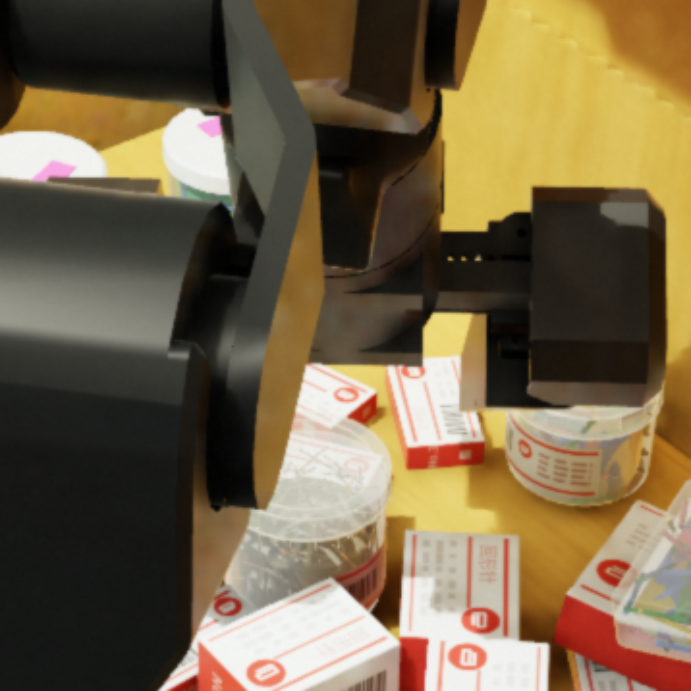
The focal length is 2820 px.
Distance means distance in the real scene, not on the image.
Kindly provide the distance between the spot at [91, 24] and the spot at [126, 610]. ~0.106 m
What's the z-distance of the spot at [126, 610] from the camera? ~0.418 m
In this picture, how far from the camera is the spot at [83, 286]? ~0.407 m
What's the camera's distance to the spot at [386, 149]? ~0.696 m
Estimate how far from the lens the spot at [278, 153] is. ~0.447 m
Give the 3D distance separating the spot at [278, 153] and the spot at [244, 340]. ~0.044 m
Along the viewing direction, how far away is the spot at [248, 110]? ~0.462 m
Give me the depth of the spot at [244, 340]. ~0.414 m
